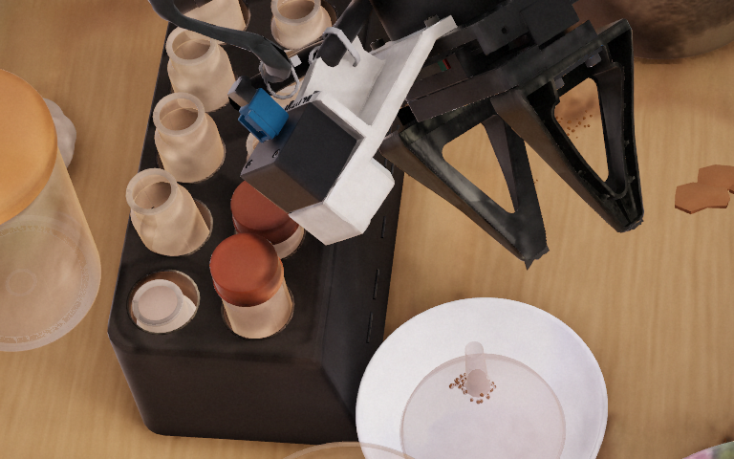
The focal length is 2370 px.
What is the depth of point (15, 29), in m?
1.26
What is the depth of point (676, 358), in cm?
111.9
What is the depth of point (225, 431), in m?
1.11
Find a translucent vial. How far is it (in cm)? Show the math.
Position in the image: (174, 115)
Opposite edges: (172, 93), (200, 179)
Apparent size = sqrt((200 - 172)^2 + (179 - 93)^2) = 90 px
Physical size ≈ 4.3 cm
Depth = focal length * physical size / apparent size = 2370 * 4.3 / 90 = 113.2 cm
